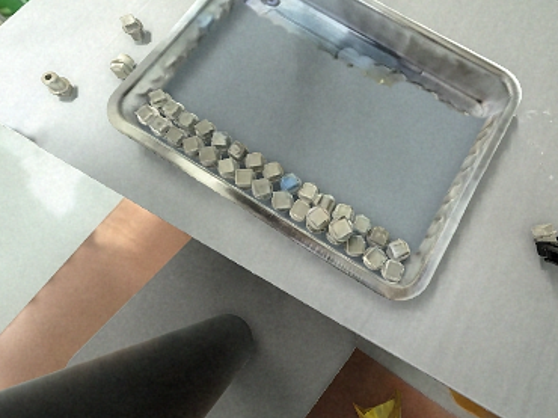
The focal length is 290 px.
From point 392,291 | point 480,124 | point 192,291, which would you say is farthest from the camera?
point 192,291

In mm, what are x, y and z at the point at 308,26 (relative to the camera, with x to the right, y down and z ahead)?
(50, -281, 431)

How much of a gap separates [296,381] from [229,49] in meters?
0.661

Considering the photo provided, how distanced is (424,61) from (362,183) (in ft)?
0.681

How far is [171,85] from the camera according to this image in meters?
0.423

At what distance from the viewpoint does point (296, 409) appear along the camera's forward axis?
63.4 cm

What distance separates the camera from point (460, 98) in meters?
0.382

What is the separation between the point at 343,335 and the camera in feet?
2.161

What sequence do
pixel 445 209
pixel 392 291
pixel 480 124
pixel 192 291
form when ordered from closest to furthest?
pixel 392 291, pixel 445 209, pixel 480 124, pixel 192 291

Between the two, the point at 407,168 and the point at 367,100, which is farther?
the point at 367,100

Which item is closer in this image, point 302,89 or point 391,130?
point 391,130

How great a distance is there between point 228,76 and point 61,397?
386 millimetres

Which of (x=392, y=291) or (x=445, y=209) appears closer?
(x=392, y=291)

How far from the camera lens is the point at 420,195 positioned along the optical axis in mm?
358

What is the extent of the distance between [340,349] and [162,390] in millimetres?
469

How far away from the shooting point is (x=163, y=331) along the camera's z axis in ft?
2.319

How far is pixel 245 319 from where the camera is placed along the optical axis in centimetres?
69.3

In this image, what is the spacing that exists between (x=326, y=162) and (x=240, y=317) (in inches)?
18.36

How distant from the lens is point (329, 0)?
40.8cm

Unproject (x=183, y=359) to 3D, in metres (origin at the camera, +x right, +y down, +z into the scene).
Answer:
(-0.103, 0.170, 0.353)

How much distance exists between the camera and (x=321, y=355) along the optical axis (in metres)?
0.654

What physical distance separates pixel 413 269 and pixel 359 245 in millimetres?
69

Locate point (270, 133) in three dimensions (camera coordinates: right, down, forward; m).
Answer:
(-0.006, -0.106, 0.399)
